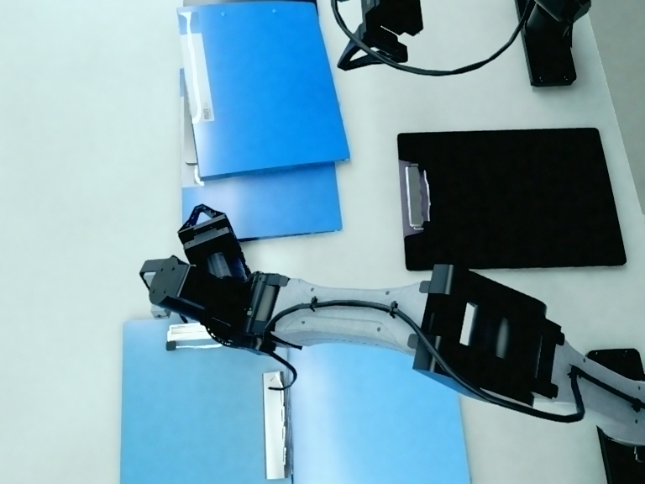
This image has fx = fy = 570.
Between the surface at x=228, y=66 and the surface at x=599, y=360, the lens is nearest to the surface at x=599, y=360.
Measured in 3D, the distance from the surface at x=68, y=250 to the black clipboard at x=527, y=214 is 686 mm.
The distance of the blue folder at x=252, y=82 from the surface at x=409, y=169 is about 281 mm.
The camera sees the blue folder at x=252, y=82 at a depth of 896 mm.
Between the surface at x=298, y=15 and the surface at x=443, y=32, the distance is 245 mm.
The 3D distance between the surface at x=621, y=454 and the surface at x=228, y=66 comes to 778 mm.
